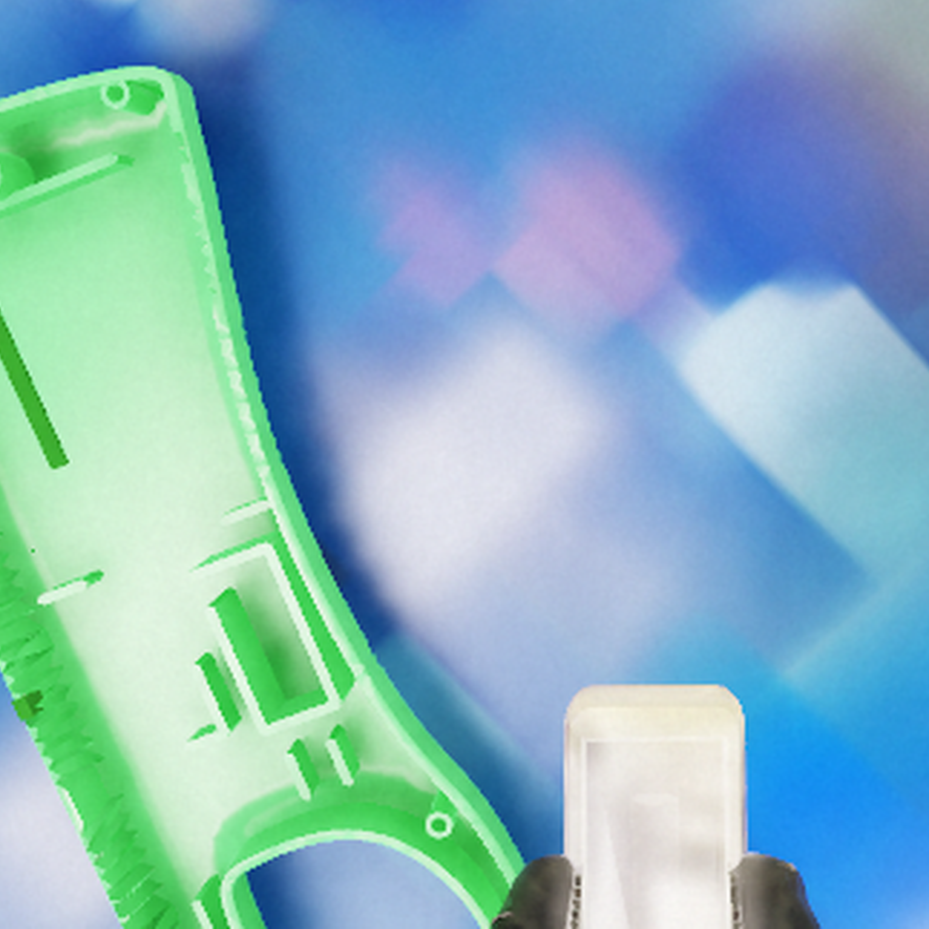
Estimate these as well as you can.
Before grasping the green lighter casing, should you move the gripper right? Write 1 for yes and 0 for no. 0
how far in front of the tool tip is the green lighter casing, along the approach Approx. 43mm.
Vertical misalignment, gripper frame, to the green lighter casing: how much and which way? Offset is 4mm up.
